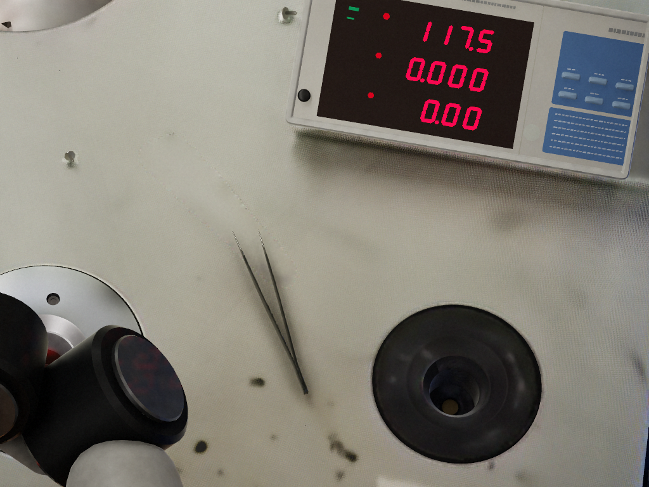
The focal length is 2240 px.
Question: What's the camera's distance to the black tweezers at (298,372)?
Answer: Around 1.3 m.

Question: What's the camera's distance to the black test socket at (472,408)?
Answer: Around 1.4 m.

Question: What's the camera's distance to the surface at (345,78)?
Answer: Around 1.3 m.

Question: What's the camera's distance to the surface at (102,137)?
Answer: Around 1.4 m.

Question: What's the camera's distance to the surface at (514,142)?
Answer: Around 1.3 m.

